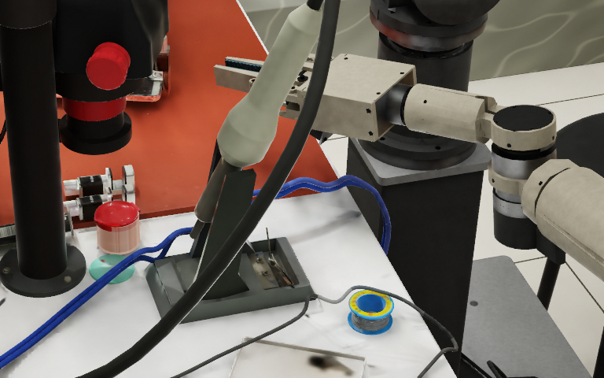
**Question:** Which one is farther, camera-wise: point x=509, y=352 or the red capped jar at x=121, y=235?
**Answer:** Point x=509, y=352.

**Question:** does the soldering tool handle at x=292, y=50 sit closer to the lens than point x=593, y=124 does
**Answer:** Yes.

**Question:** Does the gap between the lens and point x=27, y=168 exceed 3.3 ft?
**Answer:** Yes.

